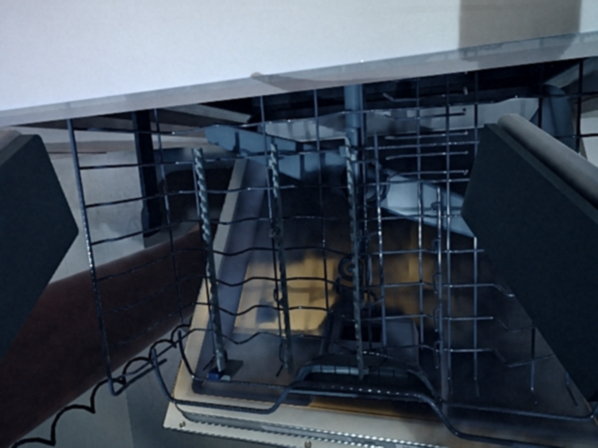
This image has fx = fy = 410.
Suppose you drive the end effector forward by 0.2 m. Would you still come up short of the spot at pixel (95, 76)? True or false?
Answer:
false
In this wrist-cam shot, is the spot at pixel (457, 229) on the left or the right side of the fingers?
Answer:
right
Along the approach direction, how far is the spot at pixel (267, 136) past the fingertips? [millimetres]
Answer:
397 mm
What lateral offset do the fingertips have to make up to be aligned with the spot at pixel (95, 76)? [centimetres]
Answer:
7.1 cm to the left
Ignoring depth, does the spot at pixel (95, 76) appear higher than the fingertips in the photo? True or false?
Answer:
true
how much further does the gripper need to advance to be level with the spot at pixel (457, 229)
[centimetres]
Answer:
27.7 cm
